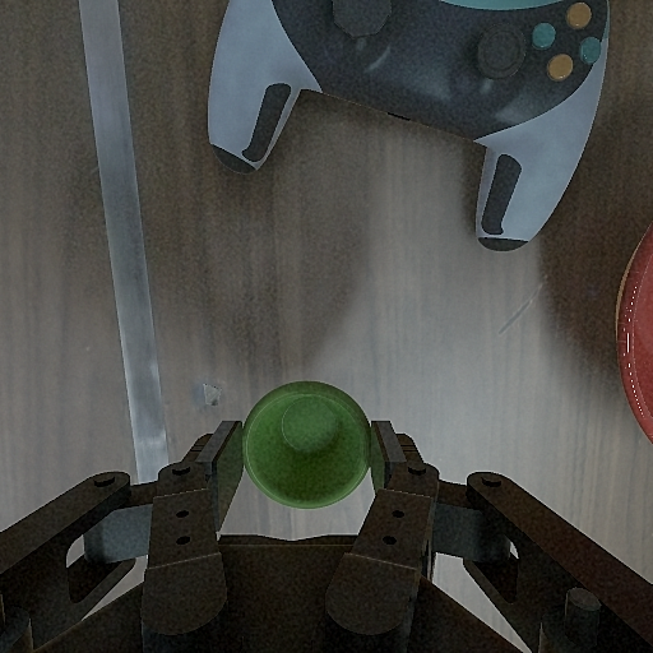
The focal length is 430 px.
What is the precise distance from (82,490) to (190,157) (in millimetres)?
158

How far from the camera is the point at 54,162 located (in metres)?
0.21

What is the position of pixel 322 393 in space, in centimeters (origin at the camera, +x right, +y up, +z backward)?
(-0.2, -2.5, -15.8)

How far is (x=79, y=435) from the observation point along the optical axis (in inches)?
9.09

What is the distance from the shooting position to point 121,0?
19.4cm

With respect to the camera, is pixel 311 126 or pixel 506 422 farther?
pixel 506 422

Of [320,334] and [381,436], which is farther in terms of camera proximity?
[320,334]

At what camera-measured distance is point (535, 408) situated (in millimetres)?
232

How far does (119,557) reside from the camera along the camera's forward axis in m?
0.11

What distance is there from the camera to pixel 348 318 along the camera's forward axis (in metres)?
0.22

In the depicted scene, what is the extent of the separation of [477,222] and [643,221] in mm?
90

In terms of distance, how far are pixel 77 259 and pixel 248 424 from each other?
13.0 centimetres

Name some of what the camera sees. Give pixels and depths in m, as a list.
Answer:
- green stacking cup (293, 444): 0.186 m

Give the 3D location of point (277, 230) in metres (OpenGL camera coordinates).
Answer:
(-0.024, 0.048, -0.213)

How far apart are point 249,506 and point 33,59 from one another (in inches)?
9.71

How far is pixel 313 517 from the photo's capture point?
0.792 ft

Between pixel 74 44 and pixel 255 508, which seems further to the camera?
pixel 255 508

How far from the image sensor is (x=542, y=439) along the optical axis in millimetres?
235
